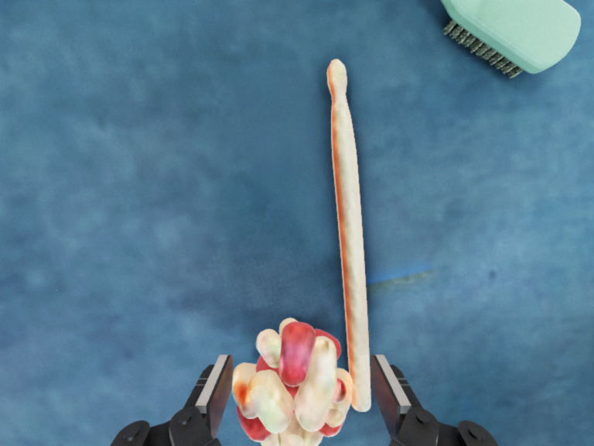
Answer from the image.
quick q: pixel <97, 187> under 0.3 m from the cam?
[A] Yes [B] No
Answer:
A
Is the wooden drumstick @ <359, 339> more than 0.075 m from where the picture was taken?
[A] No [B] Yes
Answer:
B
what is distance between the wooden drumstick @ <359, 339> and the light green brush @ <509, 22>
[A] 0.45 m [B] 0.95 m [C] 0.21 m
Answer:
C
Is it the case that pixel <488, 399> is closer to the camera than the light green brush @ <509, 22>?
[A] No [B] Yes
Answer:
A
